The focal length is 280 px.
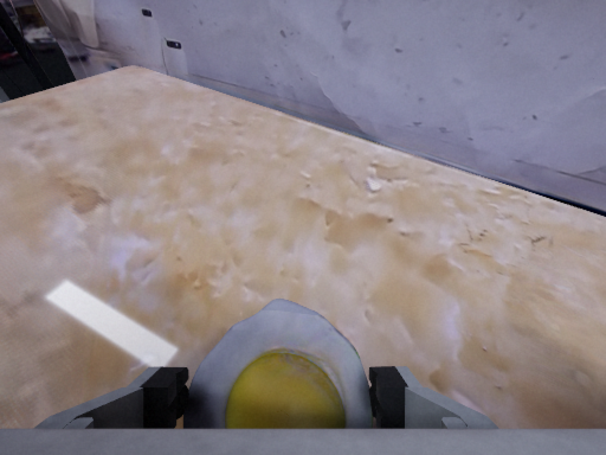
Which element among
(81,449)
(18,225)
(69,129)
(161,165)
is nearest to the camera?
(81,449)

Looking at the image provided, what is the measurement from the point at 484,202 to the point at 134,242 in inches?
12.72

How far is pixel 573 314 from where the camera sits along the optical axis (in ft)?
0.644

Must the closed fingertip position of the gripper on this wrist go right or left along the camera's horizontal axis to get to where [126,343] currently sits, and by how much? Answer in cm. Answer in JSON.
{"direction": "left", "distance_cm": 10.0}

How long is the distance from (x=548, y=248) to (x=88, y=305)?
1.183ft

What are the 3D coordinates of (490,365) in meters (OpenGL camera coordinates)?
(0.116, -0.085, -0.171)

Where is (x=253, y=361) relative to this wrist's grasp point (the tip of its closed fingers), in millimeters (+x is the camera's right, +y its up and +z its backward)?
(-11, 7, -2)

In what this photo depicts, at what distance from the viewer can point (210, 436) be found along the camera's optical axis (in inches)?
2.39

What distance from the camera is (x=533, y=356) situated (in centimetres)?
17.6

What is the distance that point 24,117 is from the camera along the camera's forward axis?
353mm

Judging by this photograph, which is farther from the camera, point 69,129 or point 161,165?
point 69,129

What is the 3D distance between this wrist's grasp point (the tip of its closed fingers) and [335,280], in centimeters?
10.3

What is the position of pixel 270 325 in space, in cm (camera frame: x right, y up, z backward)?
(-1.5, -4.5, -12.9)

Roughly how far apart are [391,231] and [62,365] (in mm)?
246

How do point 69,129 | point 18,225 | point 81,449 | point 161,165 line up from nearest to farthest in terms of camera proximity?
point 81,449, point 18,225, point 161,165, point 69,129

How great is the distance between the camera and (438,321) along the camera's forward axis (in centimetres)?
18.9

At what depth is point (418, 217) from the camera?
257mm

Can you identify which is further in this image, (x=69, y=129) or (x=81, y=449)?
(x=69, y=129)

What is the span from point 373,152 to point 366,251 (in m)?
0.152

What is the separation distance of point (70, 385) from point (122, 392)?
102 mm

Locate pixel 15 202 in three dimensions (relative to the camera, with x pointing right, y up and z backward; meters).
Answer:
(-0.260, 0.023, -0.252)

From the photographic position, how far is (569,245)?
0.787 ft

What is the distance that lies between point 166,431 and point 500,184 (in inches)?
13.66

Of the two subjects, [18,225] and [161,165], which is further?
[161,165]

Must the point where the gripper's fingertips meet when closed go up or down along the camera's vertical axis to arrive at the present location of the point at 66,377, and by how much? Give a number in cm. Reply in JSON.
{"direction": "down", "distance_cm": 2.2}

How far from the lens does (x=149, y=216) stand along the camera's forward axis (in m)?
0.246

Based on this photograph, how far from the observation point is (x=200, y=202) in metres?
0.260
